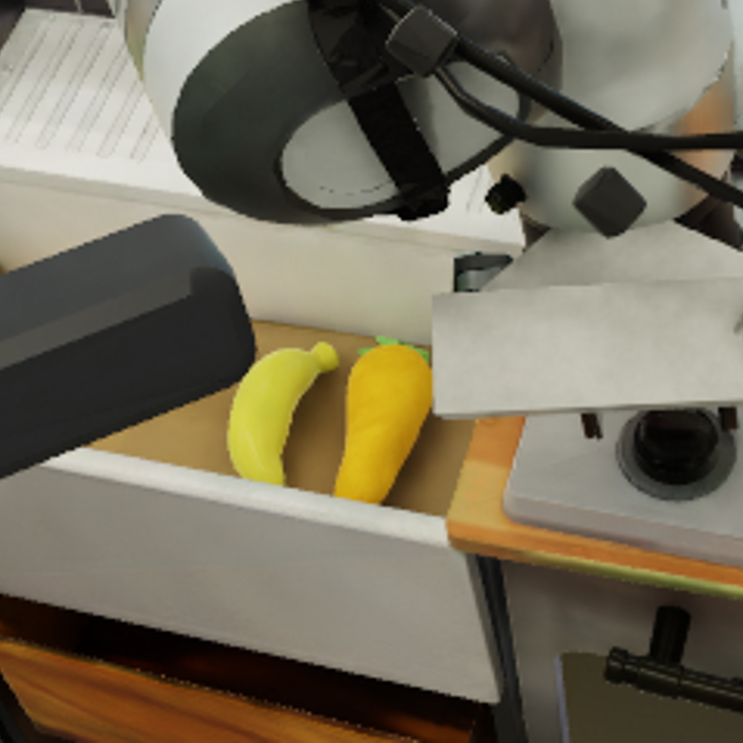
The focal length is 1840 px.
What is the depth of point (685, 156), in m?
0.568
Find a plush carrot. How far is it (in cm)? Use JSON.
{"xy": [383, 380], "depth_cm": 90.5}
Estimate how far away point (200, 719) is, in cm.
104.2
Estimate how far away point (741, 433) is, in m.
0.779
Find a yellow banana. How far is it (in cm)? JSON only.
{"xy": [247, 443], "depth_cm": 89.2}
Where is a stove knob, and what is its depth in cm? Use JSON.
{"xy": [685, 443], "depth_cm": 76.4}
